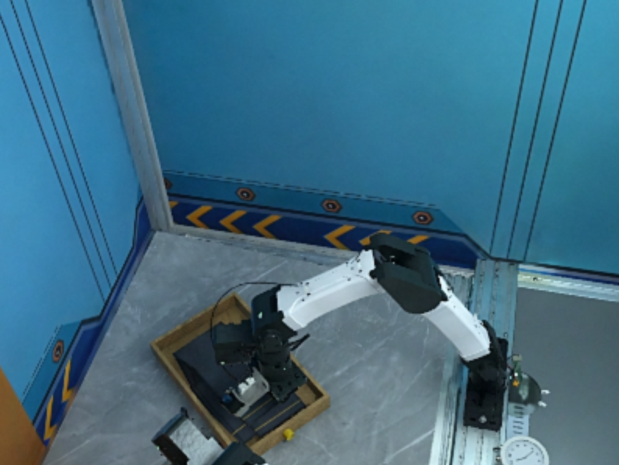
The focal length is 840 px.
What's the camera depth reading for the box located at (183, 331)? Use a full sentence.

The picture puts the box located at (183, 331) at a depth of 171 cm.

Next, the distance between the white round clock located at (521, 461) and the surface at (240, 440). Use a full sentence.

The distance of the white round clock located at (521, 461) from the surface at (240, 440) is about 50 cm.

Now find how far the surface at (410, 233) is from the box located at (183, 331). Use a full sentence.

The distance of the box located at (183, 331) from the surface at (410, 233) is about 53 cm.

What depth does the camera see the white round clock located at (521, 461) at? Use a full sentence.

The estimated depth of the white round clock located at (521, 461) from the camera is 150 cm.

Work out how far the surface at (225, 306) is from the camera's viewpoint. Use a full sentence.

The z-distance from the camera to the surface at (225, 306) is 175 cm.

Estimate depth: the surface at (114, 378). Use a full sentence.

From the viewpoint of this photo, the surface at (114, 378) is 167 cm away.

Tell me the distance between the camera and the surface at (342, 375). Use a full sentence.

The range from the camera to the surface at (342, 375) is 166 cm.

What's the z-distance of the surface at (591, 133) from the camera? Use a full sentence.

The depth of the surface at (591, 133) is 152 cm.

